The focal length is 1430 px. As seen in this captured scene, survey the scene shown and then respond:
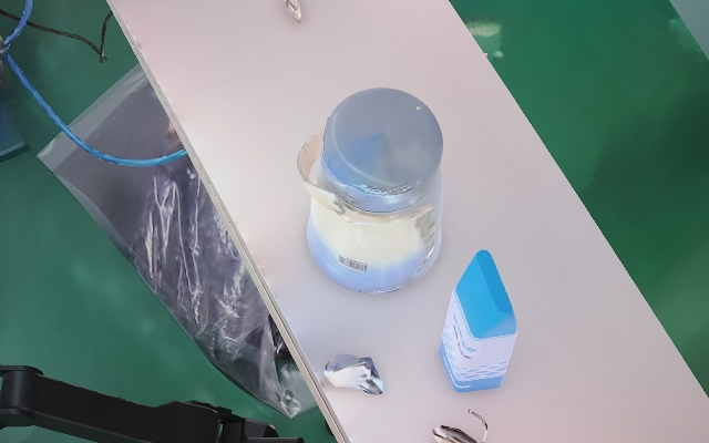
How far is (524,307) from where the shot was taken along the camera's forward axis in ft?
4.466

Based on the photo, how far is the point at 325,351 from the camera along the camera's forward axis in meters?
1.332

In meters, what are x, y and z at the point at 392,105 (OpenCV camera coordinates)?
(0.033, -0.100, 1.240)

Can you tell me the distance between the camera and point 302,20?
1502 millimetres

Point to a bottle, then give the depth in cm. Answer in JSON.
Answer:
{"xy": [400, 238], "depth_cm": 127.8}

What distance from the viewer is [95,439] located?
139.5 centimetres

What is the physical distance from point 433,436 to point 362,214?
213 mm

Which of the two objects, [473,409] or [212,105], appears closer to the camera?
[473,409]

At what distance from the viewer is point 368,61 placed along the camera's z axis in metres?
1.482

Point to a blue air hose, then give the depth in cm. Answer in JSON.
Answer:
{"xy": [76, 138], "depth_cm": 179.0}

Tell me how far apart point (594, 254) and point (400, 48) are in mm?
299

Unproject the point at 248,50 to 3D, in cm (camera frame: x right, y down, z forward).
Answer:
(-10.9, -17.7, 148.2)

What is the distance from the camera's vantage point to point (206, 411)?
1.439 metres

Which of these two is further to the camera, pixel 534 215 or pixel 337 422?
pixel 534 215

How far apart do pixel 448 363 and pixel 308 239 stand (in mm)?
185

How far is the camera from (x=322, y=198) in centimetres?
124.8

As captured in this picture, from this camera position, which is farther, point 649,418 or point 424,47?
point 424,47

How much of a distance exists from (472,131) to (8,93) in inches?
29.95

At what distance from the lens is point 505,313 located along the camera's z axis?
3.786 feet
